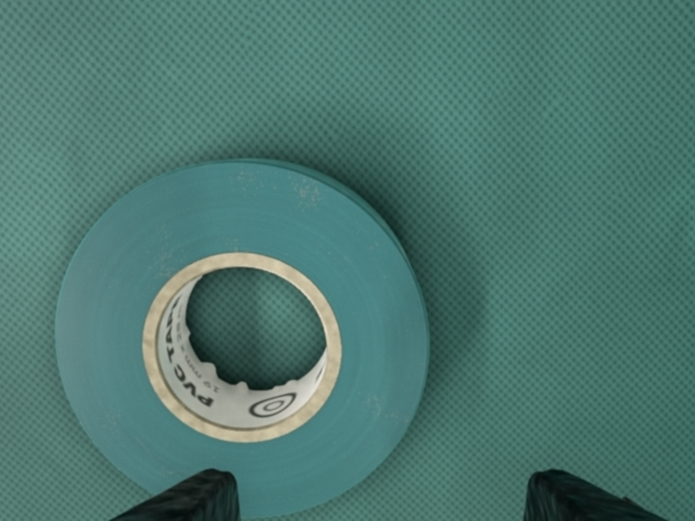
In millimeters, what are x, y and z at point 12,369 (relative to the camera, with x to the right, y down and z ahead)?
(-75, 25, 138)

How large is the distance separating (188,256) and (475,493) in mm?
86

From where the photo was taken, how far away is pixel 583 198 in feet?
0.423

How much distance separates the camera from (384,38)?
0.406 ft

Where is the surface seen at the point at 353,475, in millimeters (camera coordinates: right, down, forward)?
(1, 42, 119)

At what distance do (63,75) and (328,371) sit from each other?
0.081m

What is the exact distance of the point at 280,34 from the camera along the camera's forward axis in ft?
0.407

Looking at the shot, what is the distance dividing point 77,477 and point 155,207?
0.074m

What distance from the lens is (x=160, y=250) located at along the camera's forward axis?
0.366 feet

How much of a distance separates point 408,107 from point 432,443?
75 millimetres

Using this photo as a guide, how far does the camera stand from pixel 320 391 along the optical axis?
0.380 feet

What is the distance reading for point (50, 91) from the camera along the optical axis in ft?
0.417

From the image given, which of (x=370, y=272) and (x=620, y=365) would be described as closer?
(x=370, y=272)

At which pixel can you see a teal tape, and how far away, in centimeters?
[318,439], 11.8 centimeters

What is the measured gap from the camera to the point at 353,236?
11.0cm

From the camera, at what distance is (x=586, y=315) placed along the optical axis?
13.4cm
